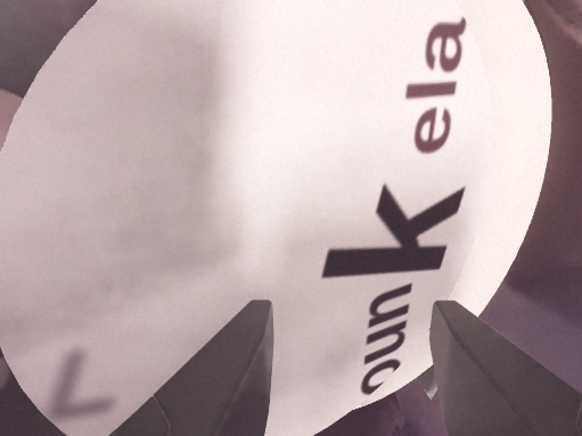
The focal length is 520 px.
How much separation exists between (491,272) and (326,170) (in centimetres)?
9.5

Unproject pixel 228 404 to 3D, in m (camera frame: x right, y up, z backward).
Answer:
(-0.008, -0.024, -0.068)

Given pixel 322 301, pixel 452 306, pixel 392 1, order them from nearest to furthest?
pixel 452 306, pixel 392 1, pixel 322 301

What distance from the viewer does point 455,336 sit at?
85 millimetres

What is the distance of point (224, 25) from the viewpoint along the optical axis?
0.325ft

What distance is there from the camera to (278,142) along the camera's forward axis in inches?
4.51

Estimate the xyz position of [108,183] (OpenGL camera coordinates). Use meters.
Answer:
(-0.033, 0.006, -0.098)

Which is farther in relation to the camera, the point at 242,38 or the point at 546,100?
the point at 546,100

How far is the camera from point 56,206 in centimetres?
9.4

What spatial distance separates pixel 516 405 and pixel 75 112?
0.08 metres

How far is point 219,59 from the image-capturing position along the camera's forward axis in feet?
0.33

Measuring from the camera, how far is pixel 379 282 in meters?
0.15

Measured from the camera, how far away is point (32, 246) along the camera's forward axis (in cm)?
9.5

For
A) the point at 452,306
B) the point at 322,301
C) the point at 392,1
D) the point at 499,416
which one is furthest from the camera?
the point at 322,301

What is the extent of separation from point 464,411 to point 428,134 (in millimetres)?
79

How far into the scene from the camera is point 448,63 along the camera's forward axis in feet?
0.44

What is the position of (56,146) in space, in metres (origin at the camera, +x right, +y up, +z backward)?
(-0.040, 0.012, -0.091)

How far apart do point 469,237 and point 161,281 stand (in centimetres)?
10.2

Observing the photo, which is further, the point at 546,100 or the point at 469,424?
the point at 546,100

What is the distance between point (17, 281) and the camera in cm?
9.5

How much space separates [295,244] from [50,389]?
6.0cm

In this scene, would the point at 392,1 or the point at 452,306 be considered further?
the point at 392,1
